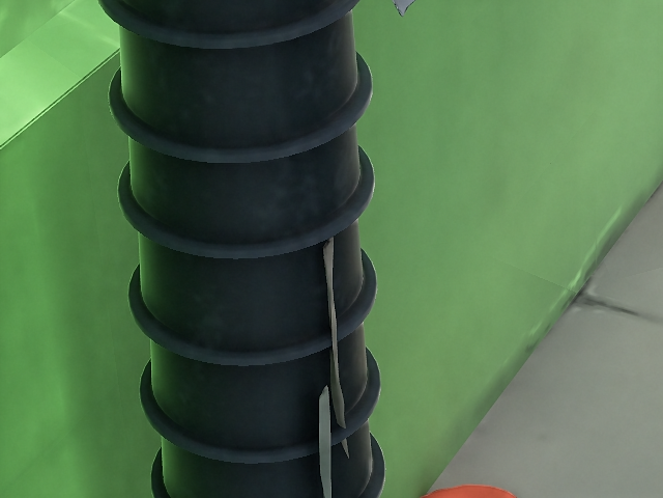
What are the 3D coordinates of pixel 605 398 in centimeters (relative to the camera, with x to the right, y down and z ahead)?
(14.0, 7.7, 118.6)

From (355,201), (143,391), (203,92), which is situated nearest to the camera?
(203,92)

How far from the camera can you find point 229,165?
0.677m

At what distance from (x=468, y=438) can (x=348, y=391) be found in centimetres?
42.4

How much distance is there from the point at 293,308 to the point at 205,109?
0.251 feet

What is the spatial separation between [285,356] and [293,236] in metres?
0.042

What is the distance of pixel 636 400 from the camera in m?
1.184

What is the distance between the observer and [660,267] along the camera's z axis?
1281 mm

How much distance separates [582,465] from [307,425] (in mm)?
429

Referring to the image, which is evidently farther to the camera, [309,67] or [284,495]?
[284,495]

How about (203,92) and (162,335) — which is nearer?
(203,92)

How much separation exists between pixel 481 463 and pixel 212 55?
526 mm

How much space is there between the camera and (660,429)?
116.5cm

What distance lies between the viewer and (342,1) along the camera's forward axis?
66.1 centimetres

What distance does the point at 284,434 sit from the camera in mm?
735

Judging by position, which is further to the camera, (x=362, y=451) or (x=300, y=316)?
(x=362, y=451)

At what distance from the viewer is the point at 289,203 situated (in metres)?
0.687

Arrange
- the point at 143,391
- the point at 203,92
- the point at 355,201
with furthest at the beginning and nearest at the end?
the point at 143,391, the point at 355,201, the point at 203,92

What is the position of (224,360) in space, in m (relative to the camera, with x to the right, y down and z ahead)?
(-0.033, 0.034, 0.711)

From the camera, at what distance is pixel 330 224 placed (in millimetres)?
697

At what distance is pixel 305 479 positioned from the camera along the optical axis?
0.749 metres

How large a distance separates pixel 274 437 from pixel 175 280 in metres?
0.064

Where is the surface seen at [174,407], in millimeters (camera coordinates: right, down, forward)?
(-50, 51, 743)
